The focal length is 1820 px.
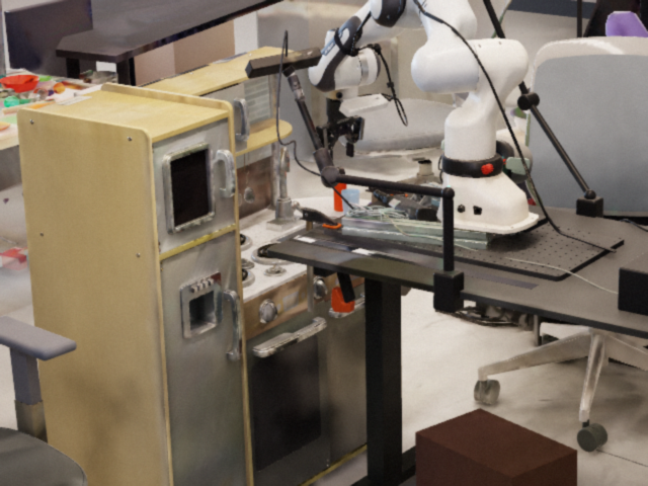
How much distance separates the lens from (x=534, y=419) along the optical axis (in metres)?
4.778

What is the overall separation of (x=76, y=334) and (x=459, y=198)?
2.959ft

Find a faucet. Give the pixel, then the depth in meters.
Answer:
[282,184], 4.553 meters

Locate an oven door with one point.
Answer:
(299, 442)

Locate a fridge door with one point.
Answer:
[192, 380]

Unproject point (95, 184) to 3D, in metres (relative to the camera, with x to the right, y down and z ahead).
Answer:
(-0.486, -0.124, 3.868)

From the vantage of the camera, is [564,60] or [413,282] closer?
[413,282]

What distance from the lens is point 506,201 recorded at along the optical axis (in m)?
3.863

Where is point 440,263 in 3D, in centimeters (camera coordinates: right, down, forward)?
(24.7, 4.4, 384.5)

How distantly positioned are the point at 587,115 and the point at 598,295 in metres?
1.274

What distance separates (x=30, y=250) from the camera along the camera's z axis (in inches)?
159.53

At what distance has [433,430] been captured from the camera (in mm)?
4320

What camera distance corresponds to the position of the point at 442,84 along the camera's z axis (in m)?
3.820

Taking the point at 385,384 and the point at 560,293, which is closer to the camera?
the point at 560,293

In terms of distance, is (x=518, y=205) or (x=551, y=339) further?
(x=551, y=339)

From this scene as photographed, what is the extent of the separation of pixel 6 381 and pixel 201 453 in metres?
1.251

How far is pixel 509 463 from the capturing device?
4137 mm

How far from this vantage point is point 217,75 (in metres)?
4.358

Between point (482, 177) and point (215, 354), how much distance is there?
0.719 meters

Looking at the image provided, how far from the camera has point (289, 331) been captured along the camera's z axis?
425.7 centimetres
